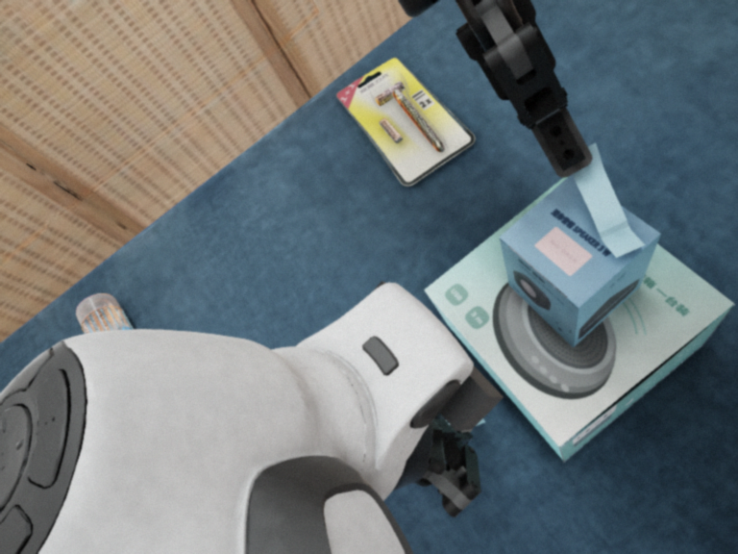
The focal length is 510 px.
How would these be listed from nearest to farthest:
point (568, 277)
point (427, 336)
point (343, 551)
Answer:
point (343, 551) < point (427, 336) < point (568, 277)

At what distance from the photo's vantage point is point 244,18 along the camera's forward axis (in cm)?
95.1

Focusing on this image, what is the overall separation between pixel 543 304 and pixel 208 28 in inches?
33.14

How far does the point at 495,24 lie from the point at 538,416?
265mm

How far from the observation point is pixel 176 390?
0.157 metres

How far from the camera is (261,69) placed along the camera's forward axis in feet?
3.434

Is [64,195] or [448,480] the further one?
[64,195]

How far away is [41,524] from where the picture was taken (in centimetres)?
12.6

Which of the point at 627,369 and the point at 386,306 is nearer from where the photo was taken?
the point at 386,306

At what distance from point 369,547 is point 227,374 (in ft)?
0.243

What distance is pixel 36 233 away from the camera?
1021 millimetres

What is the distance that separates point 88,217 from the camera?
107.2cm

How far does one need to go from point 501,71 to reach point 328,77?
3.280 ft

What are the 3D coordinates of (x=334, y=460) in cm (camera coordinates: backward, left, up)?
(-19.4, 1.3, -7.0)

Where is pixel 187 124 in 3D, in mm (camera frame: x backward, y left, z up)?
(-1046, 371, 312)

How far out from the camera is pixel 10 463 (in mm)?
142

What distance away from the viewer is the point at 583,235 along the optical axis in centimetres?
33.0
